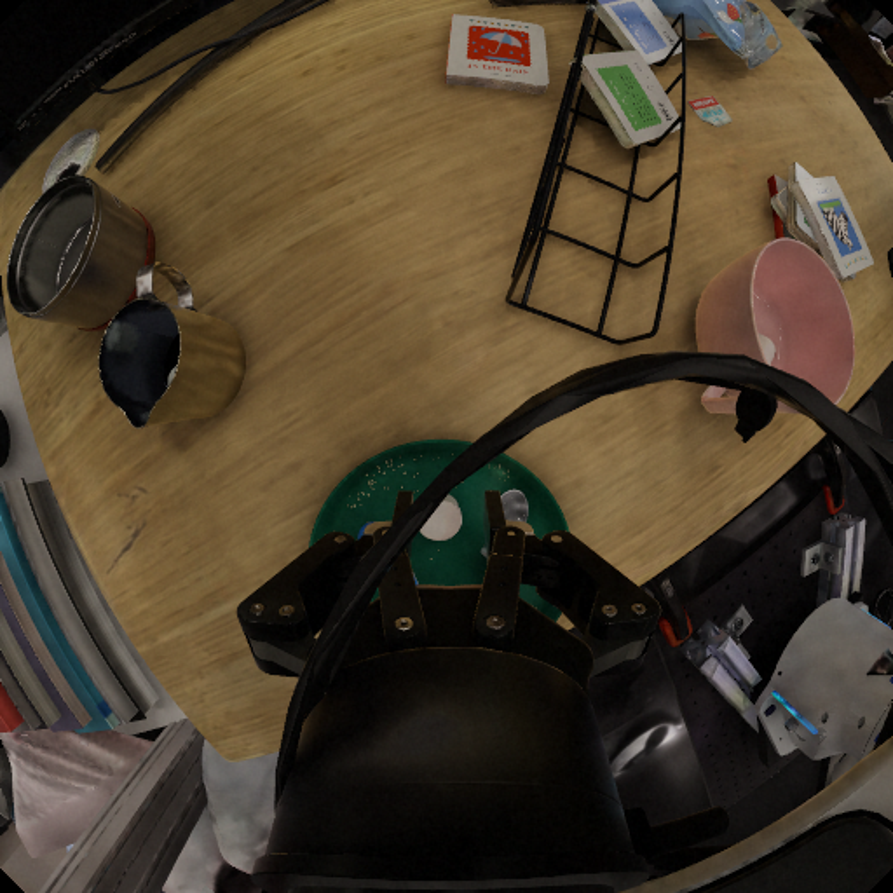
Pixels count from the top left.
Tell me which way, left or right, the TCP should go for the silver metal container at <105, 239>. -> Left.
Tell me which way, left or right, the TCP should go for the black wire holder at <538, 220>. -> Right.
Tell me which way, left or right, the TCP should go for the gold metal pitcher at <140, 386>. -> Left.
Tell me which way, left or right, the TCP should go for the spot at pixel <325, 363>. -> Left.
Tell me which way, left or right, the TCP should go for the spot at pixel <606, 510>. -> Right.
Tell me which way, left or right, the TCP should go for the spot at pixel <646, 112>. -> Right.
